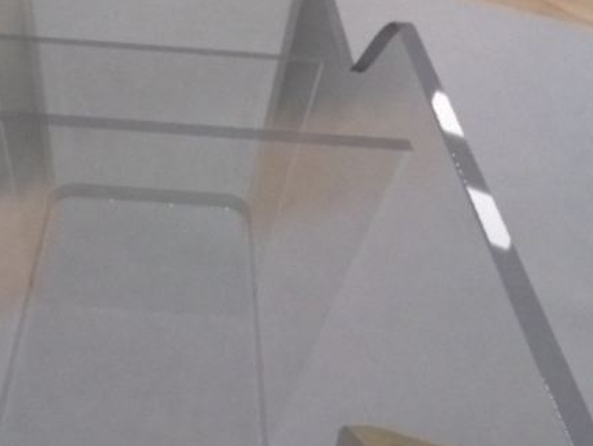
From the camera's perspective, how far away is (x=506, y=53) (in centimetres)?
28.8

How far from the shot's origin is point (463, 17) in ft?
1.004

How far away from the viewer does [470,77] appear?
270mm

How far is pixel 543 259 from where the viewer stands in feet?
0.665

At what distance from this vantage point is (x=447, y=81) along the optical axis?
26.5 cm

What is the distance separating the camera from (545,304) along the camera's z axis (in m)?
0.190
